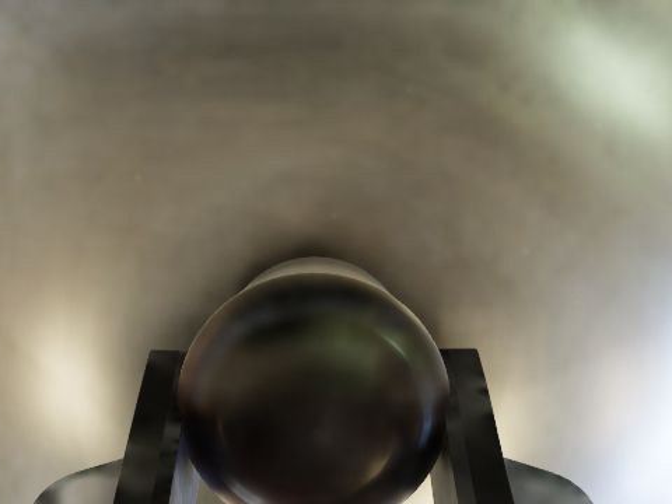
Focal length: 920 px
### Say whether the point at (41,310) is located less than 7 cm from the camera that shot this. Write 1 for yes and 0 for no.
0

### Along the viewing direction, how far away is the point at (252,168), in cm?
16.1 cm

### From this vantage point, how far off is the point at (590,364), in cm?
17.2 cm

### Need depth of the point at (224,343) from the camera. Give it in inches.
5.2 in

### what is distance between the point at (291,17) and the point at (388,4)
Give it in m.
0.017 m

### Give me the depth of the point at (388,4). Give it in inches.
6.3 in

